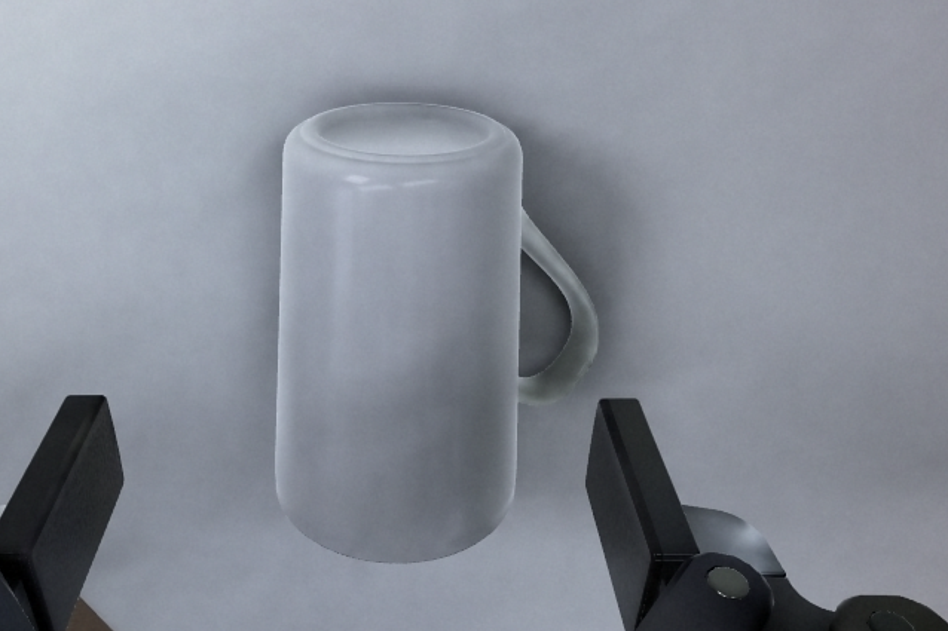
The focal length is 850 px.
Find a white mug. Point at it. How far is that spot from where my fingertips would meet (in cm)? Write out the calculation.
Where the fingertips would meet: at (355, 389), depth ≈ 16.5 cm
White mug: at (416, 459), depth ≈ 25.0 cm
Forward = object depth - fingertip depth = 25.0 - 16.5 = 8.5 cm
Right of the fingertips ≈ 1.4 cm
Down from the fingertips ≈ 3.0 cm
Total distance = sqrt(forward^2 + right^2 + down^2) = sqrt(8.5^2 + 1.4^2 + 3.0^2) = 9.1 cm
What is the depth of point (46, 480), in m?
0.128
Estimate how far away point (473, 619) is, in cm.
40.6
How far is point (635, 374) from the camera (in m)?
0.330
